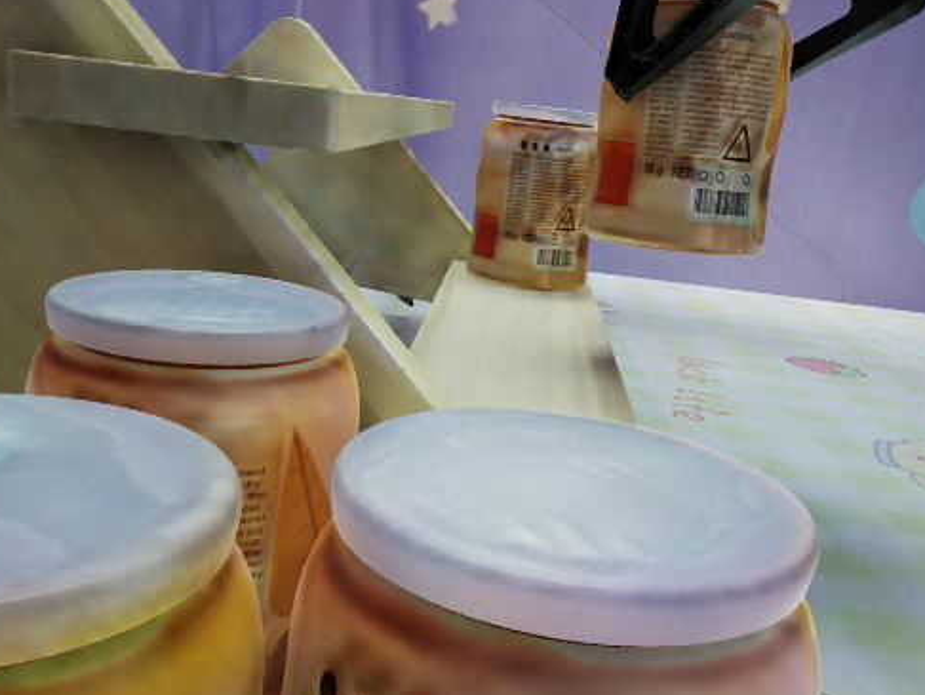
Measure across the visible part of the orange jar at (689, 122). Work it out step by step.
Physical span ≈ 6.2 cm
Opposite edges: (597, 111), (779, 133)
Span in pixels = √((779 − 597)² + (133 − 111)²) = 183 px
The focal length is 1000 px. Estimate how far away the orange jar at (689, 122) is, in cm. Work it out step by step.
Depth = focal length × physical span ÷ span in pixels = 1000 × 6.2 ÷ 183 = 33.9 cm
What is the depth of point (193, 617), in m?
0.096
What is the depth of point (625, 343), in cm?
62.4
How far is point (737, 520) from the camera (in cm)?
11.1
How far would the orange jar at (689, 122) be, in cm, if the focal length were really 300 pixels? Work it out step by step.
Depth = focal length × physical span ÷ span in pixels = 300 × 6.2 ÷ 183 = 10.2 cm
